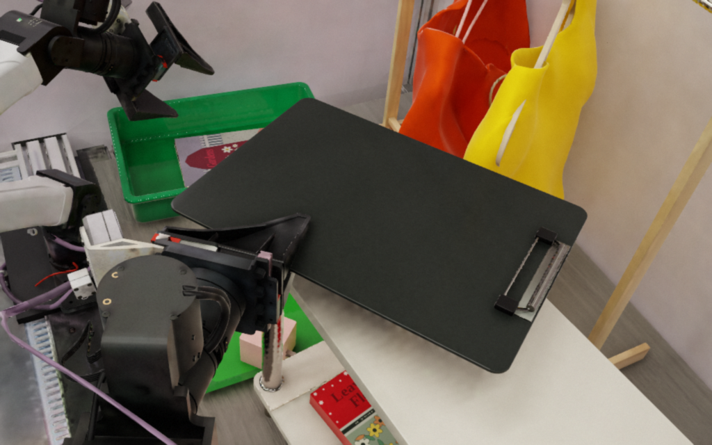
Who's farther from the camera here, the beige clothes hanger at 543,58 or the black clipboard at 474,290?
I'd go with the beige clothes hanger.
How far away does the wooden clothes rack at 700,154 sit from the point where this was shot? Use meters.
The camera is 0.679 metres from the wooden clothes rack at 700,154.
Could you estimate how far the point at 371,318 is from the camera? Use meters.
It's 0.618 metres away.
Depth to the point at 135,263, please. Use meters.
Close to 0.418 metres.
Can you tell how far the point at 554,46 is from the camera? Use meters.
About 0.835 metres from the camera.
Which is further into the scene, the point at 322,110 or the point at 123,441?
The point at 322,110 lies farther out.
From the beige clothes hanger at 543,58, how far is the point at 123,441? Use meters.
I'd say 0.582 metres.
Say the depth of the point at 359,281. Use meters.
Estimated at 0.545 metres.
